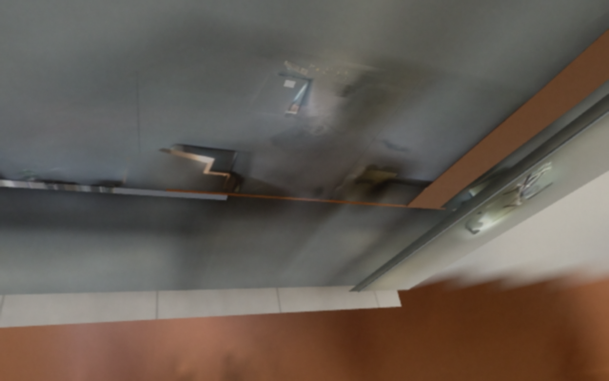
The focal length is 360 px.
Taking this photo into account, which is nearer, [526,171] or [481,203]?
[526,171]

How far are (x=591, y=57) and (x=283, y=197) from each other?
28.01 inches

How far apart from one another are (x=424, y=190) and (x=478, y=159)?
0.544 feet

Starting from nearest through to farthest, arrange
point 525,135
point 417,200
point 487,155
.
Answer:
1. point 525,135
2. point 487,155
3. point 417,200

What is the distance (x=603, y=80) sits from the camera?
725mm

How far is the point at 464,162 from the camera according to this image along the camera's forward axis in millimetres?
926

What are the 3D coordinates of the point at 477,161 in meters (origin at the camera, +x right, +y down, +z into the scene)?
(0.447, -0.075, 0.930)

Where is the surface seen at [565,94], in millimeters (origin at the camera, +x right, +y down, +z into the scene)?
(542, -198, 746)

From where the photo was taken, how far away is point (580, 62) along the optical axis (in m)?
0.674

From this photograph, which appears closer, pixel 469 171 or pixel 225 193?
pixel 225 193

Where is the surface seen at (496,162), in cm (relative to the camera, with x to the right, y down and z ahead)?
(50.5, -7.4, 94.7)

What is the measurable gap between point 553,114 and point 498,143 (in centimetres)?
12.3

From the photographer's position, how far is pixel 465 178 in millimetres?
1002

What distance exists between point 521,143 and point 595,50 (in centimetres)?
26.9

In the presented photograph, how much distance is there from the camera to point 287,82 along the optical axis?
2.040ft

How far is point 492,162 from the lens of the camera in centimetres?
94.4

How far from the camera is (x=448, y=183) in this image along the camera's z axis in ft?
3.324

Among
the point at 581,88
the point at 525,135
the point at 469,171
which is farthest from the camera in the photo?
the point at 469,171

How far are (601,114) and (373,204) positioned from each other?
1.867 feet

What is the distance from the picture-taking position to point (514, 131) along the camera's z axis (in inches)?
32.96

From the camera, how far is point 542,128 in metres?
0.839

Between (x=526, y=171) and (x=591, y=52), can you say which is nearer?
(x=591, y=52)

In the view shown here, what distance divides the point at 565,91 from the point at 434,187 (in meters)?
0.381
